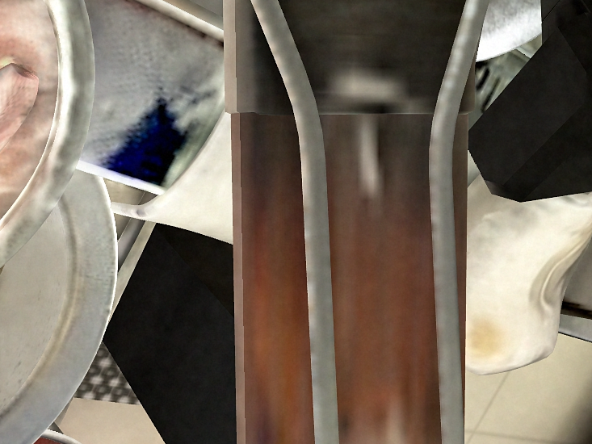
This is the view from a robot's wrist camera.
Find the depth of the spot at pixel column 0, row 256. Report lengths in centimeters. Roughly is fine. Maybe 28 cm.
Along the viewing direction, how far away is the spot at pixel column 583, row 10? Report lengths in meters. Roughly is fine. Approximately 0.28 m.
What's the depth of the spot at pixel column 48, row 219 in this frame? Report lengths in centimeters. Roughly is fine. Maybe 49 cm.
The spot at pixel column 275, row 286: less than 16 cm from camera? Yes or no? Yes.
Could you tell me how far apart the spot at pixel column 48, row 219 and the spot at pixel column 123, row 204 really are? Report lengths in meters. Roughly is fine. Approximately 0.11 m.
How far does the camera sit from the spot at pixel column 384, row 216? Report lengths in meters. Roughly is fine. Roughly 0.14 m from the viewpoint.
